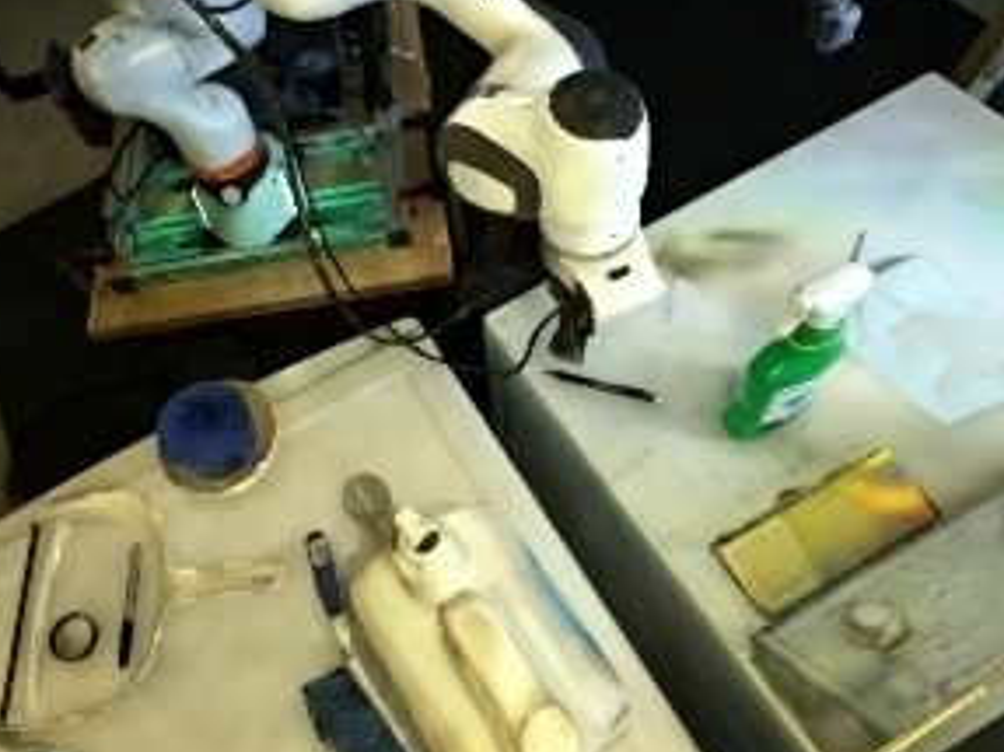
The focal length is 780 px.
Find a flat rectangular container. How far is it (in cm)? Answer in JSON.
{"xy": [816, 547], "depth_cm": 82.4}
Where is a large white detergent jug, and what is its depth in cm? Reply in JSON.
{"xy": [449, 596], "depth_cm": 60.7}
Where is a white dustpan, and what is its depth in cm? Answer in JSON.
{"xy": [103, 533], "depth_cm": 90.7}
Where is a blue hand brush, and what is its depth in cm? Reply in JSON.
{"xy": [330, 704], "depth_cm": 73.4}
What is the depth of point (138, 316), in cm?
129.0
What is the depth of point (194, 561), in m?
0.874
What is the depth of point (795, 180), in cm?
106.9
